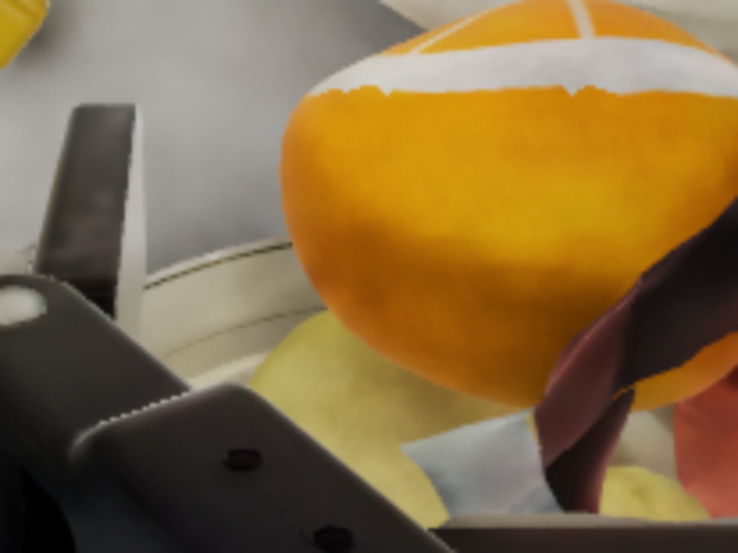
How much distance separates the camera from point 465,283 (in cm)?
15.7

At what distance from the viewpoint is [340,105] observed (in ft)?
0.54

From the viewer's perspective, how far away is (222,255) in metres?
0.20

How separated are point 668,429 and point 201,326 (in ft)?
0.23

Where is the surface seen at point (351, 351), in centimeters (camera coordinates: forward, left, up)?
(19.8, 0.2, -0.9)

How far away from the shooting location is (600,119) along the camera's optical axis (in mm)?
149

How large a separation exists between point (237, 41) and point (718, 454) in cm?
8.4

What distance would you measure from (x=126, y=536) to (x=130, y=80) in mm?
125

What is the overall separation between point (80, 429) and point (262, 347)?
118mm

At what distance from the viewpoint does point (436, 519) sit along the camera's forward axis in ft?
0.64

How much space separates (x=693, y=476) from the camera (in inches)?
8.55

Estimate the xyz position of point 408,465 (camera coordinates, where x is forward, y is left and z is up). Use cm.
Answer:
(19.3, -0.5, -2.3)

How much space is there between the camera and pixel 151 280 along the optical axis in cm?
20.6

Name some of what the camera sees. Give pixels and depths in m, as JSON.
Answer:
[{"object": "orange fruit plushie", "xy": [508, 133], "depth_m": 0.150}]

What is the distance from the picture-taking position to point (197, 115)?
216 millimetres
